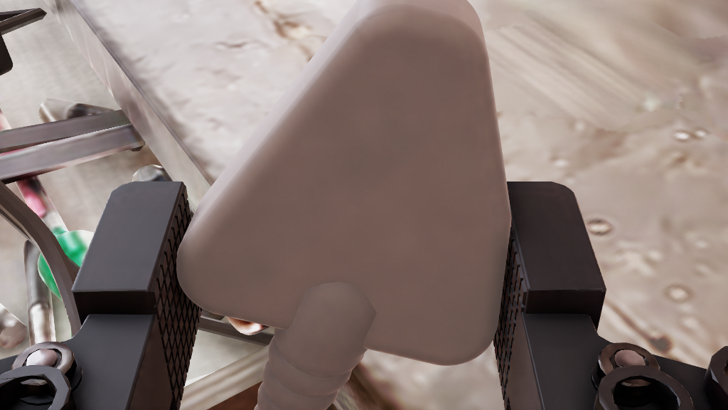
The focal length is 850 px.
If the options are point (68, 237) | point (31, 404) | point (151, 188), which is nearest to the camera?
point (31, 404)

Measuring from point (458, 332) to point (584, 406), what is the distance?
0.065ft

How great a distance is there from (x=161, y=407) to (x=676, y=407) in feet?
0.155

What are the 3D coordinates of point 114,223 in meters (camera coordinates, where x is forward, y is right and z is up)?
(0.087, -0.026, -0.002)

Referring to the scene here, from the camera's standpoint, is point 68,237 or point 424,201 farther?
point 68,237

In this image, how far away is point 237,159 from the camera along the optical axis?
9.0 centimetres

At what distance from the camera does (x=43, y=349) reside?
73mm

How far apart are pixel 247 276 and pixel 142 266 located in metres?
0.011

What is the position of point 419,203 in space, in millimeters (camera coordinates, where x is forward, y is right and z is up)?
(82, 5, 0)

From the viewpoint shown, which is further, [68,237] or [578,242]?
[68,237]

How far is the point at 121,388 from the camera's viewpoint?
73 millimetres

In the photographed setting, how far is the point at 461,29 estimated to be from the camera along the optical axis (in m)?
0.075

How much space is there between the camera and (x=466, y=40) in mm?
75

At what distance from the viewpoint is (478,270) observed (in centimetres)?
8.5

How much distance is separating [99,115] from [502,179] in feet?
0.904

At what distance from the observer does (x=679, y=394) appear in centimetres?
6.9

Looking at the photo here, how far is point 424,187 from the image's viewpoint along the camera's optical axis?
0.081 meters

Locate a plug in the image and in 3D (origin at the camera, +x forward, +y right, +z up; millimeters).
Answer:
(346, 186), at (82, -2, 2)
